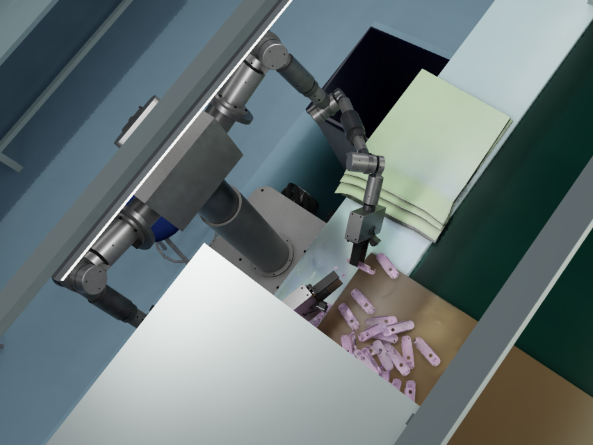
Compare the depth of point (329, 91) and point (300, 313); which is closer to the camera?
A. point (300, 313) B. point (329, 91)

A.

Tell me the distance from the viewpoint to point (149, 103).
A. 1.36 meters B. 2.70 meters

A.

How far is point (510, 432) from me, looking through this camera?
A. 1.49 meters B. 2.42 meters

A.

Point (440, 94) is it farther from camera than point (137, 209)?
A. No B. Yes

B.

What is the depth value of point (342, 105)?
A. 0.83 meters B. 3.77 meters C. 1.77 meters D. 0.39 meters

C.

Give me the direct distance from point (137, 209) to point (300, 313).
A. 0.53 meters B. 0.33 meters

A.

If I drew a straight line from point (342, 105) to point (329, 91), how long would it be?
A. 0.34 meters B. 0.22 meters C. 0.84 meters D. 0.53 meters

D.

